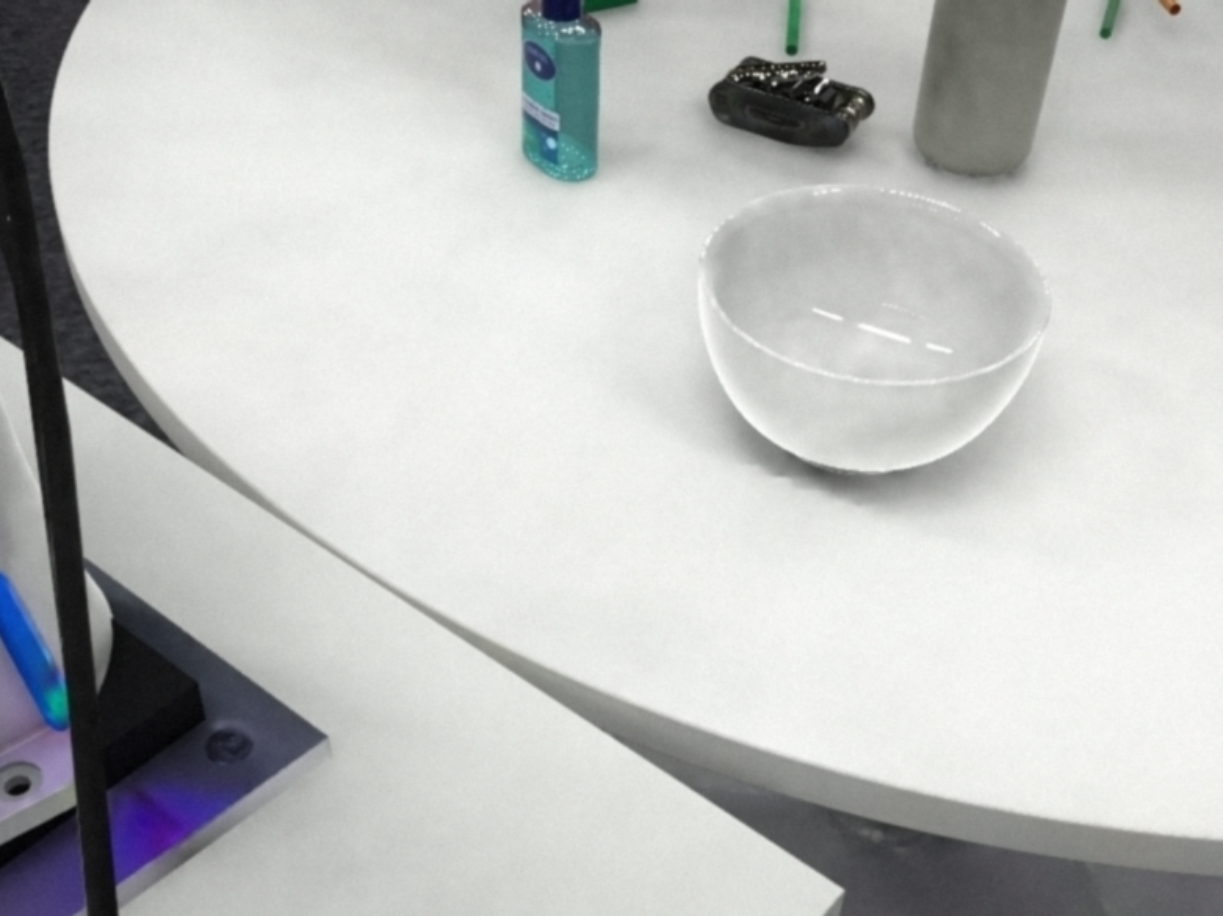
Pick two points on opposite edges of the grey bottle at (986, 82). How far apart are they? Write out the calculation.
Physical size ≈ 6.9 cm
Opposite edges: (922, 71), (1045, 93)
Apparent size = sqrt((1045 - 922)^2 + (93 - 71)^2) = 125 px
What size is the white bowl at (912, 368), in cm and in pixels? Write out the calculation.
Physical size ≈ 14.5 cm
Opposite edges: (703, 329), (1046, 329)
Apparent size = 1046 - 703 = 343 px
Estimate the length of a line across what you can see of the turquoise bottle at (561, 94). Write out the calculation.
Physical size ≈ 8.6 cm
Opposite edges: (561, 21), (561, 180)
Apparent size = 180 - 21 = 159 px
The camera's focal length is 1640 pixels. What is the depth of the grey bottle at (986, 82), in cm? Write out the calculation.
Distance from the camera = focal length * physical size / apparent size = 1640 * 6.9 / 125 = 90.5 cm
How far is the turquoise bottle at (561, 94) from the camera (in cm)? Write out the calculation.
Distance from the camera = focal length * physical size / apparent size = 1640 * 8.6 / 159 = 88.7 cm
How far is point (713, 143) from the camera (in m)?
0.944
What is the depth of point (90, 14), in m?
1.007
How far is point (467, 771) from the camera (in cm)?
60.8
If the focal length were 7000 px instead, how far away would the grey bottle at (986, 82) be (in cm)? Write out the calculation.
Distance from the camera = focal length * physical size / apparent size = 7000 * 6.9 / 125 = 386.4 cm
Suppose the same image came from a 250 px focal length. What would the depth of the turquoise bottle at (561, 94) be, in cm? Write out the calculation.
Distance from the camera = focal length * physical size / apparent size = 250 * 8.6 / 159 = 13.5 cm
